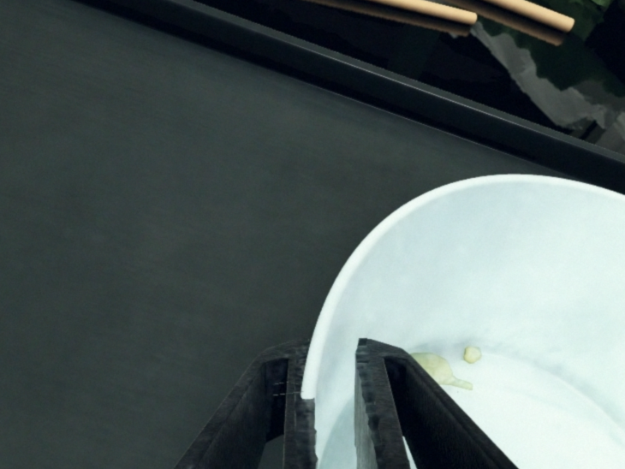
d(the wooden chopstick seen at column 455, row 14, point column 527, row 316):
19.3cm
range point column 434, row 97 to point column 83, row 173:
11.9cm
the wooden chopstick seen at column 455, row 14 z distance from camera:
28.2cm
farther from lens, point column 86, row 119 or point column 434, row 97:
point column 434, row 97
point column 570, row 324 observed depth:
13.5cm
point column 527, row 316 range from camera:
13.5cm
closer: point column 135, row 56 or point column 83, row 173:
point column 83, row 173
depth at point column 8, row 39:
18.7cm
